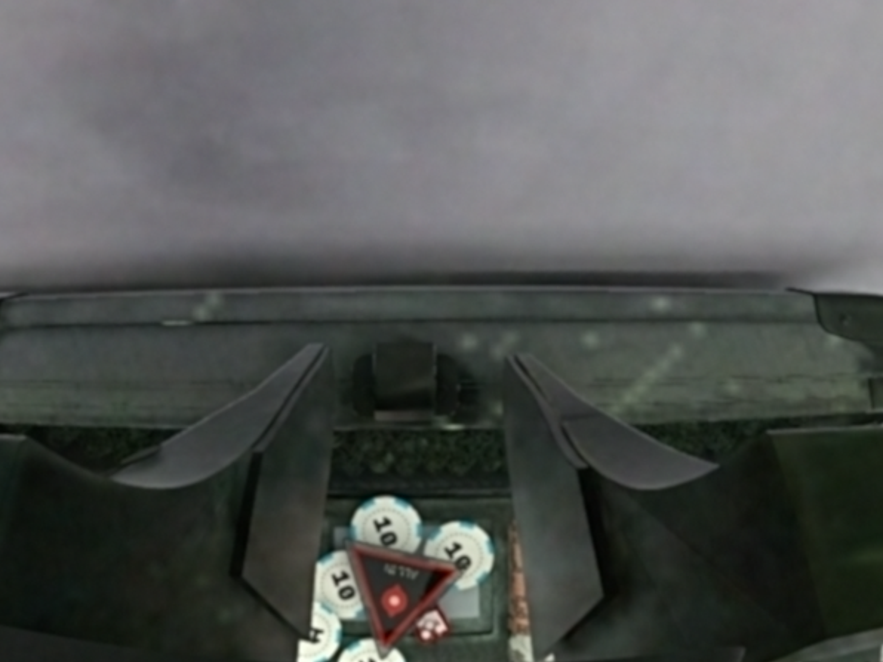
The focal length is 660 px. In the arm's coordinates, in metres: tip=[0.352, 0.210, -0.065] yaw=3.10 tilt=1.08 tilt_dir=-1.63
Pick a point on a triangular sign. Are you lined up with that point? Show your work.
Triangular sign: at (397, 573)
Spot straight below the gripper: (422, 348)
Offset right in the image ≈ -0.011 m
Offset up in the image ≈ -0.098 m
Image right, in the arm's axes = (cos(yaw), sin(yaw)) = (cos(3.10), sin(3.10)) = (-0.999, 0.042)
Image up, in the arm's axes = (-sin(yaw), cos(yaw)) = (-0.042, -0.999)
Move = offset right · image right + offset up · image up = -0.011 · (-0.999, 0.042) + (-0.098) · (-0.042, -0.999) = (0.015, 0.097) m
New position = tip + move = (0.352, 0.210) + (0.015, 0.097) = (0.367, 0.307) m
Distance to move = √(0.015² + 0.097²) = 0.098 m
Lined up (within 0.02 m)? 0.098 ≥ 0.02, so no
